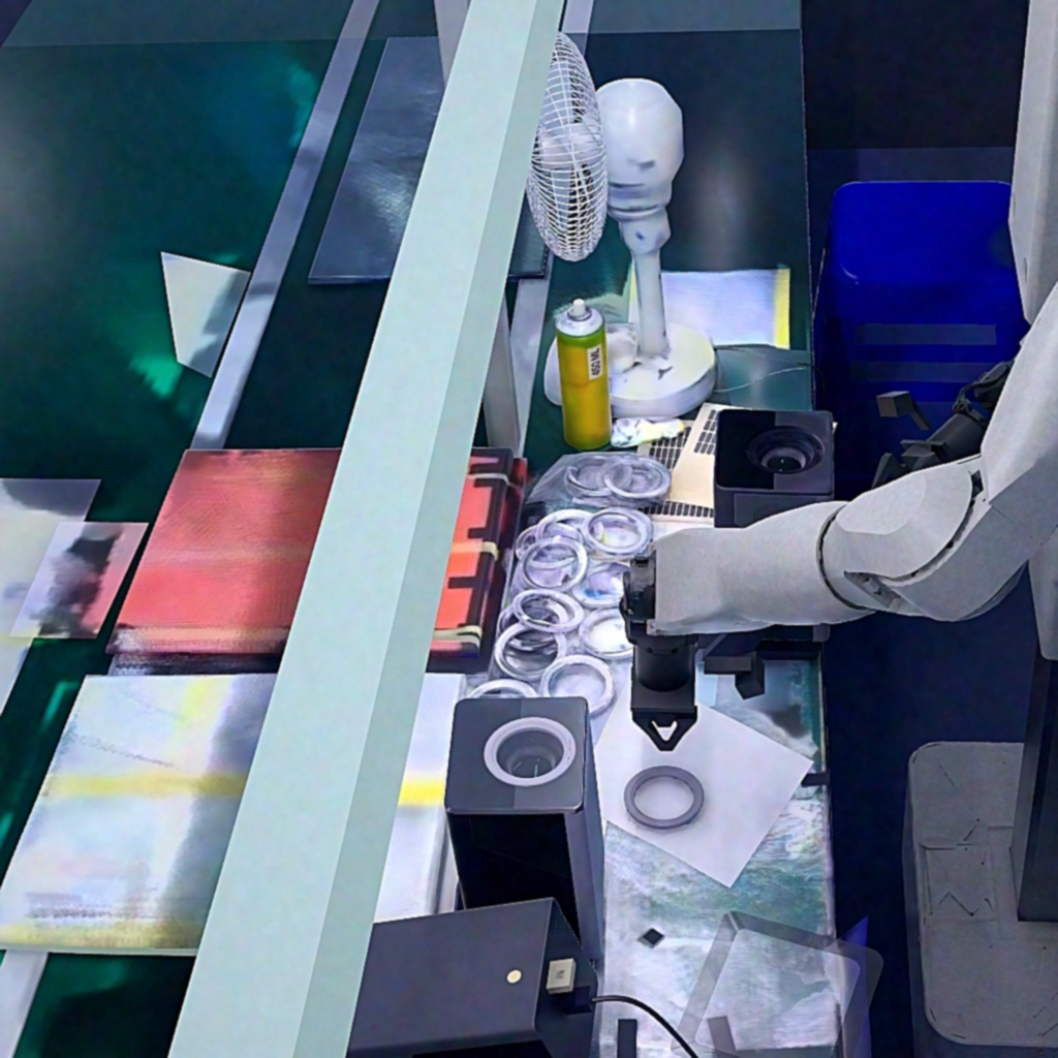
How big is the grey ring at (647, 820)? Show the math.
True size ≈ 8.5 cm
Edge pixels: (624, 797), (703, 797)
Size in the image = 703 − 624 = 79 px
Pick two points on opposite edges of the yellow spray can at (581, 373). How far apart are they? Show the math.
True size ≈ 6.2 cm
Edge pixels: (560, 375), (608, 372)
Size in the image = √((608 − 560)² + (375 − 372)²) = 48 px
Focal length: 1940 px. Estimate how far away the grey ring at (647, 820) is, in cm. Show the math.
Distance from the camera = focal length × true size / size in the image = 1940 × 8.5 / 79 = 208.7 cm
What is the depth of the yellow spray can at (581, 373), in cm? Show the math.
Distance from the camera = focal length × true size / size in the image = 1940 × 6.2 / 48 = 250.6 cm
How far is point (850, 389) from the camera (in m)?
3.250
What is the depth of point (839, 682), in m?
3.174
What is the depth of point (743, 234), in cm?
293.1
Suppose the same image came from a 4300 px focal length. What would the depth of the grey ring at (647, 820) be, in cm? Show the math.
Distance from the camera = focal length × true size / size in the image = 4300 × 8.5 / 79 = 462.7 cm
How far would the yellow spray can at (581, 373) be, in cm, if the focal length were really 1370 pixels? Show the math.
Distance from the camera = focal length × true size / size in the image = 1370 × 6.2 / 48 = 177.0 cm
